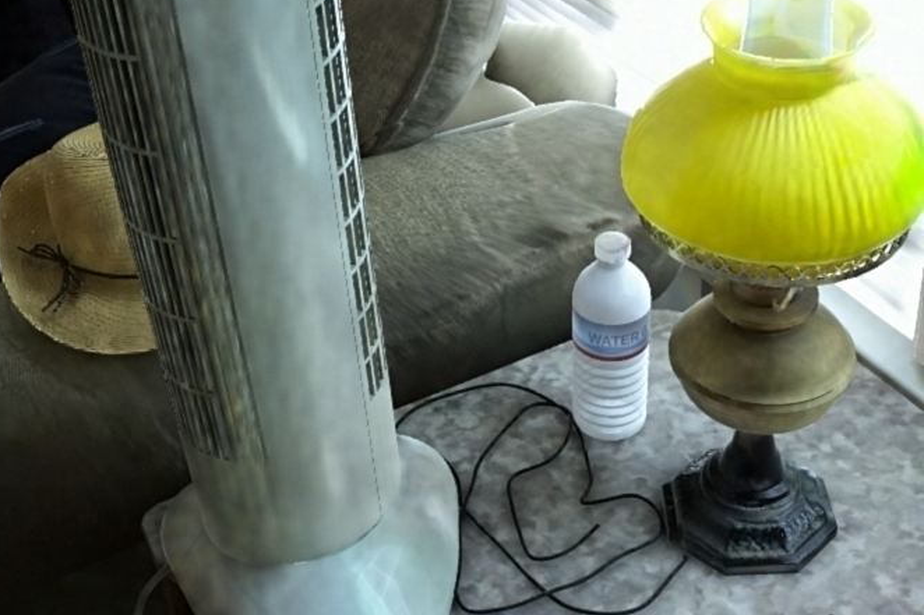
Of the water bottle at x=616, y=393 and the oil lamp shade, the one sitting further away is the water bottle.
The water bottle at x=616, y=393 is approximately 6 centimeters in width.
